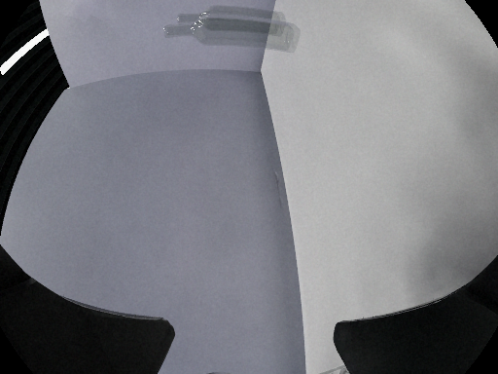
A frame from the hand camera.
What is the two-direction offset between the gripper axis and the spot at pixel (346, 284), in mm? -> 111 mm to the right; 58 mm down
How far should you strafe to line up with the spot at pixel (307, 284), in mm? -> 96 mm to the right
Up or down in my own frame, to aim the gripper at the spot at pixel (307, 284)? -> down
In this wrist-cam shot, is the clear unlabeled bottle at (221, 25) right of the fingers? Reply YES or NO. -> NO
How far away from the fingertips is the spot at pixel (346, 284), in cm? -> ~17 cm
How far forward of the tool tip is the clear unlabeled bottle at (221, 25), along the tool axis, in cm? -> ~21 cm
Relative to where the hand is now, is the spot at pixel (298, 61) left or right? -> right
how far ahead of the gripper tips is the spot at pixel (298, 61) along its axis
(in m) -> ~0.26 m
